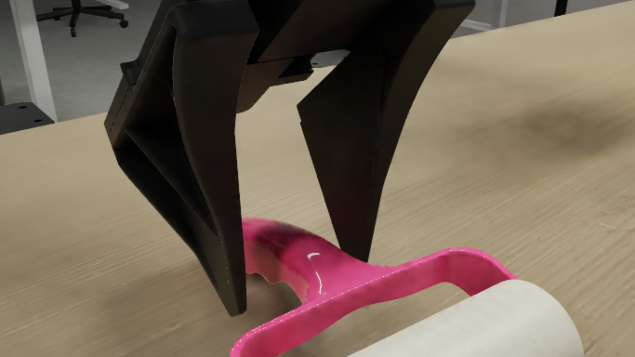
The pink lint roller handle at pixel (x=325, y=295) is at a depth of 20.8 centimetres.
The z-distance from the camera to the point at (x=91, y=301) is 27.6 centimetres.
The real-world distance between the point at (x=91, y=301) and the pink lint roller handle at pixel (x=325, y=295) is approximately 12.3 centimetres.
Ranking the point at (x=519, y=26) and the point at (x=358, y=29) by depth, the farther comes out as the point at (x=519, y=26).
